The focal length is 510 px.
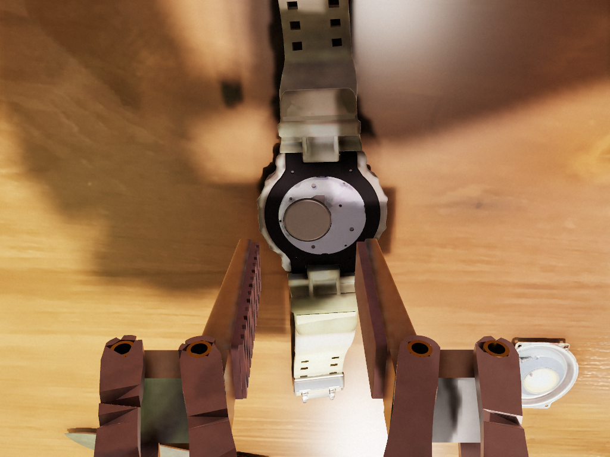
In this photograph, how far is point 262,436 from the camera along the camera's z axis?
0.290 m

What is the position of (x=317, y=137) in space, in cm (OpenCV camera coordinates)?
(0.4, -3.4, 18.8)

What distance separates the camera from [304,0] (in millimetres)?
180

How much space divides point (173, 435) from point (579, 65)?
0.627ft

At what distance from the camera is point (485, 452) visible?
0.097 m

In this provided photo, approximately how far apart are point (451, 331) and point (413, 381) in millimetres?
150

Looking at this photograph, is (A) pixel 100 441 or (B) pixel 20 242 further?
(B) pixel 20 242

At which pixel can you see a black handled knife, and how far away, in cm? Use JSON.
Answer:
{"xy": [77, 438], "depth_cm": 28.6}

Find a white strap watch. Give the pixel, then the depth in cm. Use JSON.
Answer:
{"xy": [320, 85], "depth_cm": 18.3}

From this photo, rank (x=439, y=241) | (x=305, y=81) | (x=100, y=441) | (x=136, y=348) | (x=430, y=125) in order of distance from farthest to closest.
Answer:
1. (x=439, y=241)
2. (x=430, y=125)
3. (x=305, y=81)
4. (x=136, y=348)
5. (x=100, y=441)

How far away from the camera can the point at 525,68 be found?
0.644 ft

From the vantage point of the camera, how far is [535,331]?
254 mm

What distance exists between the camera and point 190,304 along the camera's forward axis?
249mm

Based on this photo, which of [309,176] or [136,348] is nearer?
[136,348]

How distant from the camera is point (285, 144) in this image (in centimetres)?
19.3

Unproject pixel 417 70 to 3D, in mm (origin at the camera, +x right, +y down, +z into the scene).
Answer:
(43, -61, 197)

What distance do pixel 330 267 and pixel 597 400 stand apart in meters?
0.173

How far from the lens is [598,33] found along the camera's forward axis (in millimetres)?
190

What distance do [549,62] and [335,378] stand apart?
0.170 meters
